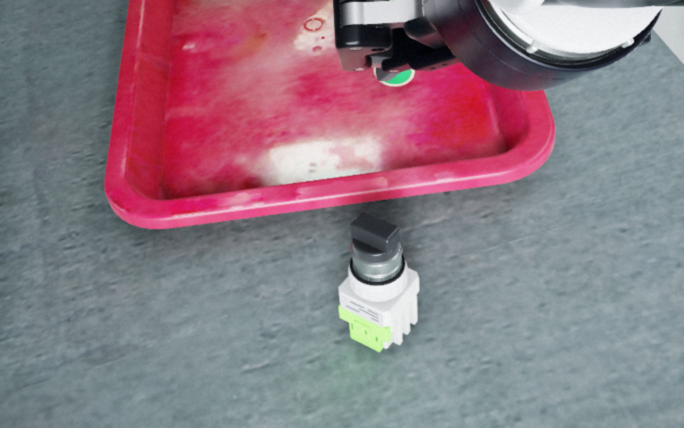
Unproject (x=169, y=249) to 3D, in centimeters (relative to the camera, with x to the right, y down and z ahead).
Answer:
(-9.7, 2.0, 52.6)

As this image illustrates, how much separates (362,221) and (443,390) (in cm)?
9.2

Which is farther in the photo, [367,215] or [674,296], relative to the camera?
[674,296]

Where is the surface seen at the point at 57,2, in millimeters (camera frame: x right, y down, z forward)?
(-216, -160, 707)

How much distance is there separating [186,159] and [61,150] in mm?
87

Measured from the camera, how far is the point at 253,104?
594mm

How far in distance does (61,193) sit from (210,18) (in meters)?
0.176

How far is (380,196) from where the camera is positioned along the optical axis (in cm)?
50.2

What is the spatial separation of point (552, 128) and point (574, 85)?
3.06 inches

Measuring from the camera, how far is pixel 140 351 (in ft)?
1.576

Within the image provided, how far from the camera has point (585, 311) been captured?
0.465 meters

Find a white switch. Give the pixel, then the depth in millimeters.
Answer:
(376,245), 423 millimeters

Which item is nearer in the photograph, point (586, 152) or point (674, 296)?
point (674, 296)

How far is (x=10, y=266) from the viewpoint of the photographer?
53.1 cm

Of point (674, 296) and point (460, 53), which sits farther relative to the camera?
point (674, 296)

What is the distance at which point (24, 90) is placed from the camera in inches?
25.13

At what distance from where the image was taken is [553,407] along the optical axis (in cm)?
43.2

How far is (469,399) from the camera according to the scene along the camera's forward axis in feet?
1.444
